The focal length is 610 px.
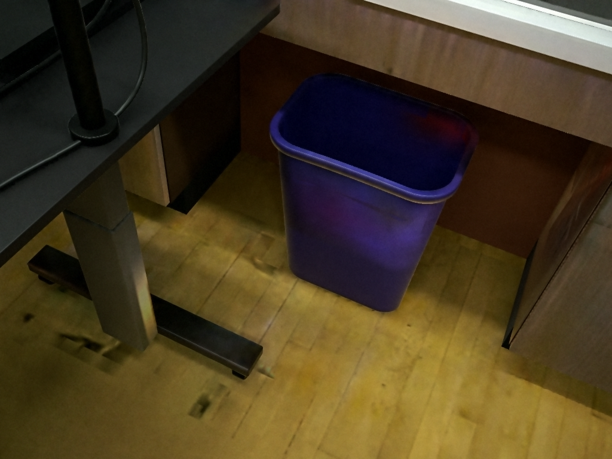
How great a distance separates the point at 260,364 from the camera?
141.0cm

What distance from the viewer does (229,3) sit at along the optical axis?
78.1 centimetres

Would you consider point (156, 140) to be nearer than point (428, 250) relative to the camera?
Yes

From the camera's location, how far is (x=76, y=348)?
1.402m

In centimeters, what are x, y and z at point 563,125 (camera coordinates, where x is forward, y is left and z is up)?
(93.6, -39.7, 16.1)

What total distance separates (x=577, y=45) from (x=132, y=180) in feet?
3.611

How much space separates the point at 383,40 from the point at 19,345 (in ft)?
3.470

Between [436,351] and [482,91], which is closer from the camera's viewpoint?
[482,91]

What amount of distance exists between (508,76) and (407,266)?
20.54 inches

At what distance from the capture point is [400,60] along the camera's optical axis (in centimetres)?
98.4

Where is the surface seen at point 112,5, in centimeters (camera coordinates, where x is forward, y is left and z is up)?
(73.7, 23.5, 27.2)

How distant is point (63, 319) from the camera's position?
57.10 inches

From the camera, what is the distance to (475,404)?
54.43 inches

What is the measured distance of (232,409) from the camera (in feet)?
4.375

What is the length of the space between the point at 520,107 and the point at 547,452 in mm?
794

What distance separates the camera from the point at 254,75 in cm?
165.7

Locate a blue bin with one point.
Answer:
[346,238]

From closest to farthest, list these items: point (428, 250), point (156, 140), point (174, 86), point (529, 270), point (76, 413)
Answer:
point (174, 86) < point (76, 413) < point (156, 140) < point (529, 270) < point (428, 250)
